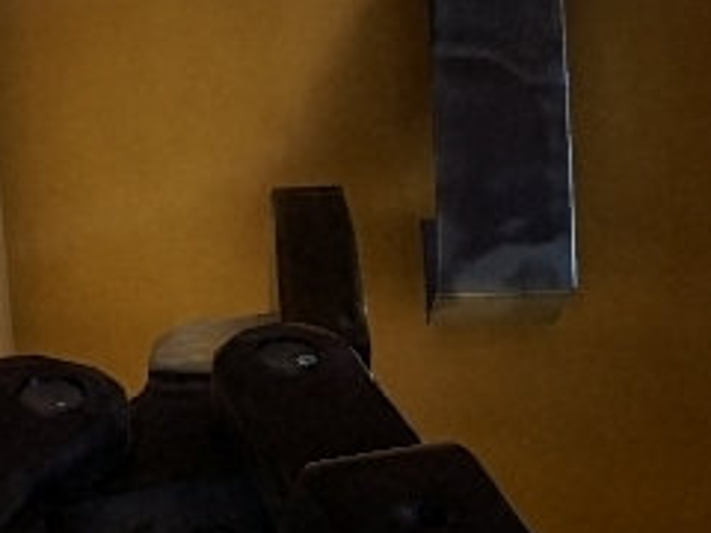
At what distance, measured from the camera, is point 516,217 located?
0.951 ft

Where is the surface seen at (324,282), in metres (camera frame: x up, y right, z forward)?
(-0.001, -0.003, 0.143)

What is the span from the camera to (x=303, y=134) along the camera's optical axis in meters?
0.313

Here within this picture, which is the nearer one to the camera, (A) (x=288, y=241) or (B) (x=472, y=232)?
(A) (x=288, y=241)

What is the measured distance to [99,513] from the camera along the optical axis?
115mm

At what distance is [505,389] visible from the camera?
34.3cm

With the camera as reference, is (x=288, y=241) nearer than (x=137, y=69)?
Yes

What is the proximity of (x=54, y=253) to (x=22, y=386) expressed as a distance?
0.687 feet

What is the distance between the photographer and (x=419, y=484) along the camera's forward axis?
9.8 centimetres

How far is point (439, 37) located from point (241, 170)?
0.052 m

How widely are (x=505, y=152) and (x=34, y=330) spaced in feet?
0.363

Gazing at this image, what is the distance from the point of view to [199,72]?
306 mm

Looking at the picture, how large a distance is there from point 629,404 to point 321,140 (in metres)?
0.092

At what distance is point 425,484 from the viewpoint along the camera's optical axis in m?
0.098

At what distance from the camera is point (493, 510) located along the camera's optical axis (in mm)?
96

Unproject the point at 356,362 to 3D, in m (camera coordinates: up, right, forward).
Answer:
(-0.007, 0.000, 0.122)

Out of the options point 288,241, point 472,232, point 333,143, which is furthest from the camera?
point 333,143

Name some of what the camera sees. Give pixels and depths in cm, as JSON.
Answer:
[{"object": "dark metallic bracket", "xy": [511, 51], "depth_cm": 29.0}]
